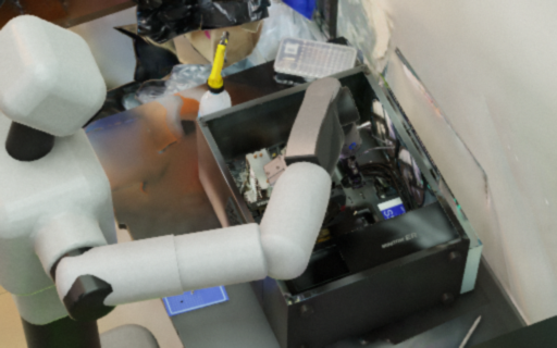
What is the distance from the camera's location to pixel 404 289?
2.75m

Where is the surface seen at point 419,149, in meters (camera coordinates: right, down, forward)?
(0.256, -0.044, 2.863)

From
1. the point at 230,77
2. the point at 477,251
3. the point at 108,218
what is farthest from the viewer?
the point at 230,77

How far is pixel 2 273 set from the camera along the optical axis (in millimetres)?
2412

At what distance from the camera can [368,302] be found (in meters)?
2.74

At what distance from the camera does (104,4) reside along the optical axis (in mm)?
3622

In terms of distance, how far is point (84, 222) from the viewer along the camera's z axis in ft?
7.64

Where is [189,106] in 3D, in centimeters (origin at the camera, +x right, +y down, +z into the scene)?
(-17.5, -13.4, 311.7)

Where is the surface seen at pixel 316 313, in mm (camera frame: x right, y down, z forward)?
(64, 239, 2692)

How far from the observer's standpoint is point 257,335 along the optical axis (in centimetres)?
281.1

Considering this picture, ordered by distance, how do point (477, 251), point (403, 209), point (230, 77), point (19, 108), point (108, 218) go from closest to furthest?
point (19, 108)
point (108, 218)
point (477, 251)
point (403, 209)
point (230, 77)

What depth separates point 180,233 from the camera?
115.70 inches

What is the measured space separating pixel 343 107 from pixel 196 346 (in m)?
0.55

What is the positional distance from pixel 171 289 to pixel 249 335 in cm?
53.8

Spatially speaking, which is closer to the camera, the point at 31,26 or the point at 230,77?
the point at 31,26

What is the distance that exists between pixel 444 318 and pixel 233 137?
51.7cm

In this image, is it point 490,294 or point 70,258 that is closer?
point 70,258

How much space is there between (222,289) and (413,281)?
35.9cm

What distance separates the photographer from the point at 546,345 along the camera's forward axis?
229.3 cm

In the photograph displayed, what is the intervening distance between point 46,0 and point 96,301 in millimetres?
1490

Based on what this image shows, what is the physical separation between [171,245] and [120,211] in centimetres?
68.7

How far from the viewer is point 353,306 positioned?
2.72 meters
